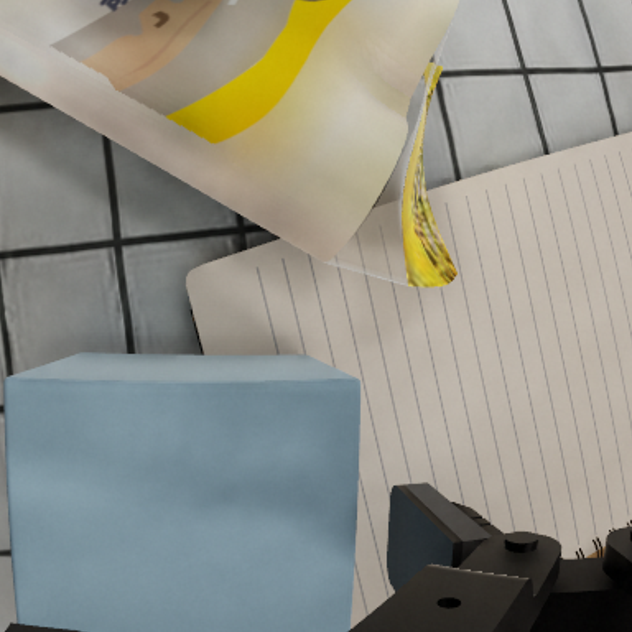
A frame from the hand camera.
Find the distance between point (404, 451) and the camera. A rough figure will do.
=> 8 in
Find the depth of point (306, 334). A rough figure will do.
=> 8 in
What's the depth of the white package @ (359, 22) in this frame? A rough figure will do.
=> 6 in
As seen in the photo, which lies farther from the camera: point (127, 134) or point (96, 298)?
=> point (96, 298)
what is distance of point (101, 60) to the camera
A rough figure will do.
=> 6 in
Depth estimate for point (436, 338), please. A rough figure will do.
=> 8 in
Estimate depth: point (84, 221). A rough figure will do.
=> 7 in
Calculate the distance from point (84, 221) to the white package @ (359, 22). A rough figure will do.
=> 4 in
